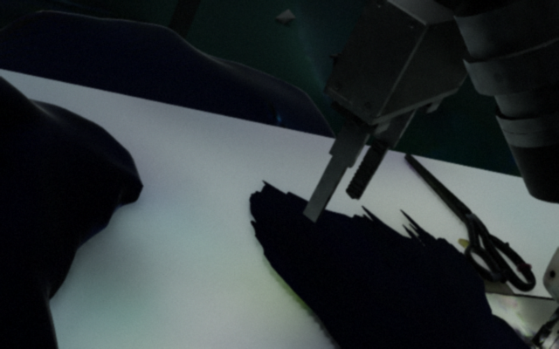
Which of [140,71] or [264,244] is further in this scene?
[140,71]

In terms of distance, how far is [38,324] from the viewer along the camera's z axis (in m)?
0.55

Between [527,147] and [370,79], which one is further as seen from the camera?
[370,79]

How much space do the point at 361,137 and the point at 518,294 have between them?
0.36 m

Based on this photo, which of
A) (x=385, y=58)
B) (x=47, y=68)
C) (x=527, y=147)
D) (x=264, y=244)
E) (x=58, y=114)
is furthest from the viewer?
(x=47, y=68)

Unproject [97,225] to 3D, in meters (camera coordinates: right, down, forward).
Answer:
(-0.139, 0.039, 0.688)

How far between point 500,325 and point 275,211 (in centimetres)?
23.3

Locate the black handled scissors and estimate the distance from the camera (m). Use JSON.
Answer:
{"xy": [500, 272], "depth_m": 0.910}

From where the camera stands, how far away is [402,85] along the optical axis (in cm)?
59.3

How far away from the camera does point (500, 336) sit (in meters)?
0.81

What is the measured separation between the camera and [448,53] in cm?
63.7

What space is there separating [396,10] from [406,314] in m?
0.31

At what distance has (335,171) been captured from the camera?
2.170 ft

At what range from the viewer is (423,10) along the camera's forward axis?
58.5cm

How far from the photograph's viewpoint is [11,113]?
0.64 metres

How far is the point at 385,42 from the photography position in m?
0.57

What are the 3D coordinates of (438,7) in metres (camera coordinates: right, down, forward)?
(0.107, -0.113, 0.607)

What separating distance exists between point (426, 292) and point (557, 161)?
0.49m
